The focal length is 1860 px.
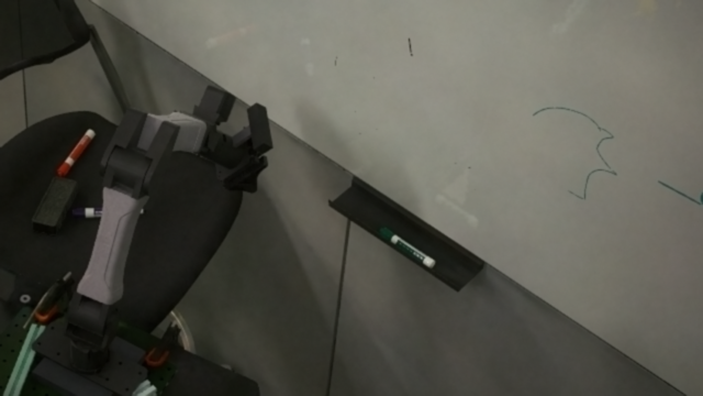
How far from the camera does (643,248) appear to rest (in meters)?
3.12

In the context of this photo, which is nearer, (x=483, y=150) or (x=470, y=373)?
(x=483, y=150)

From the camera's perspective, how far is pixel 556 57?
2994mm

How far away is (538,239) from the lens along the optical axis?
10.771 ft

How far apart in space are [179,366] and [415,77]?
2.136 ft

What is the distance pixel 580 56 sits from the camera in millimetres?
2957

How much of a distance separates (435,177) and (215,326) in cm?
100.7

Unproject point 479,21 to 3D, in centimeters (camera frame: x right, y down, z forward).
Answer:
(21.0, -29.0, 306.5)

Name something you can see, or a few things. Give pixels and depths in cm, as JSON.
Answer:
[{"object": "red marker", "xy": [69, 161], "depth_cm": 367.9}, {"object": "green marker", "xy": [425, 260], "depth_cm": 341.2}, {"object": "black whiteboard eraser", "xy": [46, 220], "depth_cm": 355.2}]

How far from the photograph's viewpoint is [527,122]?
3128 millimetres

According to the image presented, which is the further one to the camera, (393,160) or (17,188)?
(17,188)

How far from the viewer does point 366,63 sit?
3.32m

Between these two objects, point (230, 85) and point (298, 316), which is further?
point (298, 316)

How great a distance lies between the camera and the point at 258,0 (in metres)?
3.42

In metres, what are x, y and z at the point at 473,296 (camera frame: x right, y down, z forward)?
(0.230, 0.185, 3.504)

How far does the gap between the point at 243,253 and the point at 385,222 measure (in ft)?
1.84

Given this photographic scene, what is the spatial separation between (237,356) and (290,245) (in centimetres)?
50.0

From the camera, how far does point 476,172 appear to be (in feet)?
10.80
